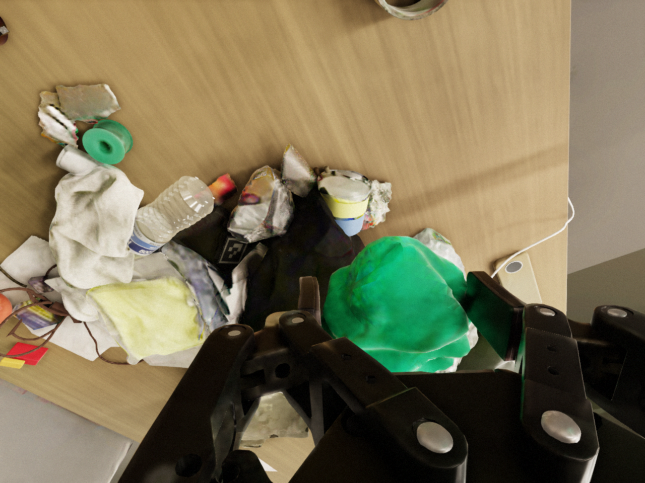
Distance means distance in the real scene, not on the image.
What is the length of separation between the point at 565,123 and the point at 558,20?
0.429 ft

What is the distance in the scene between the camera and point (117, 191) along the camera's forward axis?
0.419 m

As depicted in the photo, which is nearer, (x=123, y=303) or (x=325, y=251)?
(x=325, y=251)

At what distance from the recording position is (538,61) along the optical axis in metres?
0.410

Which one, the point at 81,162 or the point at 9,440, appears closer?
the point at 81,162

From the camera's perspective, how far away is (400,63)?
0.406 meters

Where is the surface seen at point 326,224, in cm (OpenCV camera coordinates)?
(0.5, -2.1, 44.4)

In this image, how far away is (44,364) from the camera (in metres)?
0.779

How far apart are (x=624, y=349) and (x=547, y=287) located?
663mm

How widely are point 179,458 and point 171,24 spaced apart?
0.430 m

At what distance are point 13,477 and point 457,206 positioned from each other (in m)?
1.200

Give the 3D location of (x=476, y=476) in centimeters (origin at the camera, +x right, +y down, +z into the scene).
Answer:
(2.9, 4.4, 6.5)

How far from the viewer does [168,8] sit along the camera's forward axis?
0.363 metres

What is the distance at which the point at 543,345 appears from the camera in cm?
8.9

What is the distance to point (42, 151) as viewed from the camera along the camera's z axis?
0.459 m

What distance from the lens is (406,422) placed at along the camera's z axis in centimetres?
6.5

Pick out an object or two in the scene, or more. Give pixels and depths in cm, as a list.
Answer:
- crumpled bag (271, 193): 46.3 cm
- plastic water bottle (174, 209): 45.4 cm
- green spool (114, 144): 42.6 cm
- white cloth (93, 247): 46.8 cm

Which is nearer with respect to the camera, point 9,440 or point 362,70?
point 362,70
